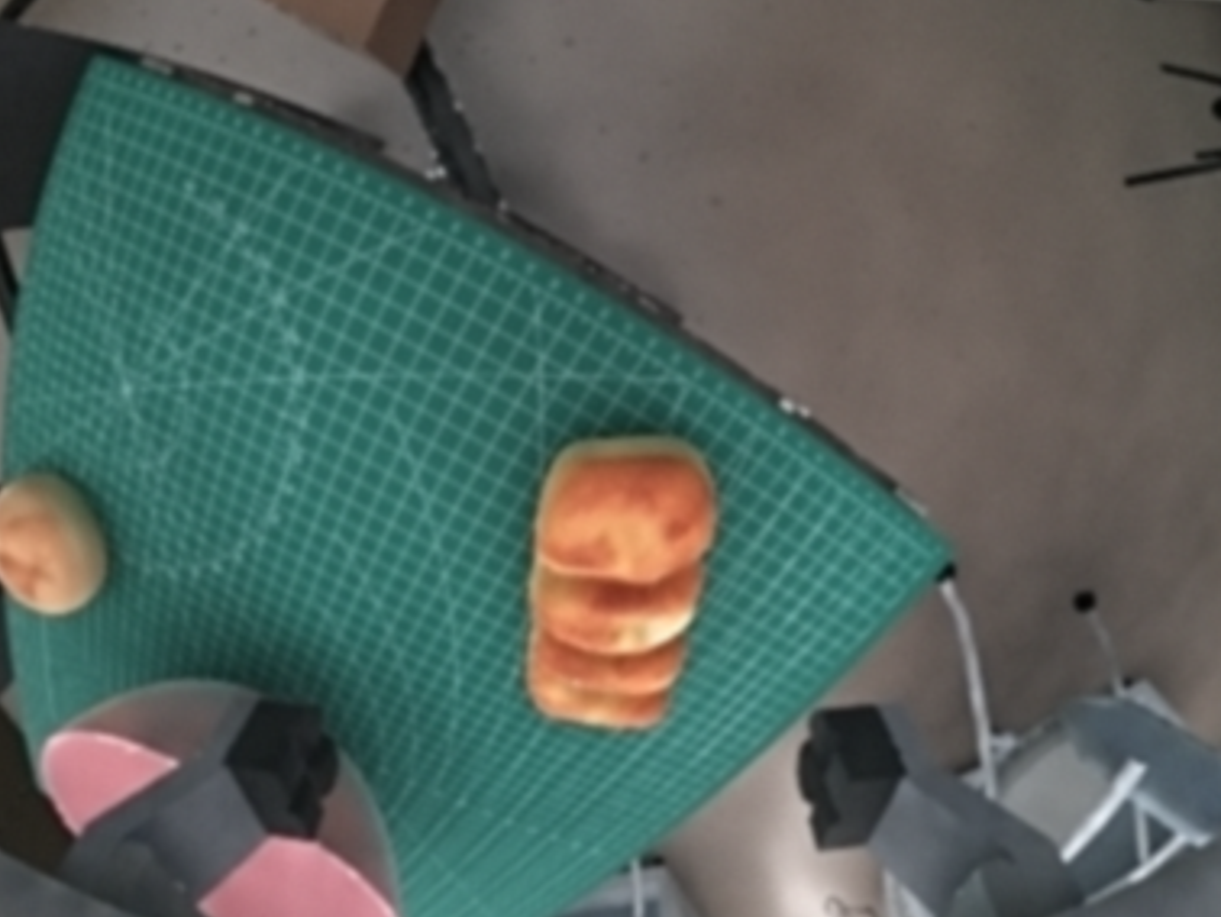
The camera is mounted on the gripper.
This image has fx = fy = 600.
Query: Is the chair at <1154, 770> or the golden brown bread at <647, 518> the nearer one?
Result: golden brown bread
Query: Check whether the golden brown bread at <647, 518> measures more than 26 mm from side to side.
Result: yes
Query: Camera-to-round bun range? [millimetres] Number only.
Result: 194
